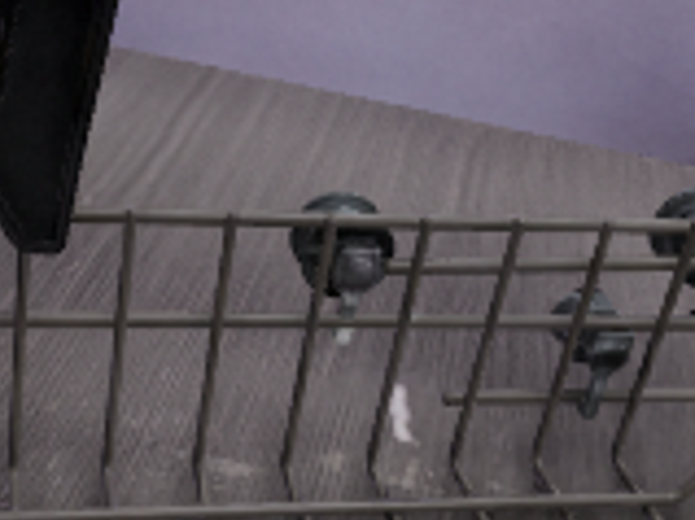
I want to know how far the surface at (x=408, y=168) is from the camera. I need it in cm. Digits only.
62.8
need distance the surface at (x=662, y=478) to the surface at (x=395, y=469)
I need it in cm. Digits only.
9.3
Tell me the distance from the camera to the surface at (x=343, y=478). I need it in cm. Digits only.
41.2
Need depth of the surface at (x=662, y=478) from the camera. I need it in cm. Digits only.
44.3
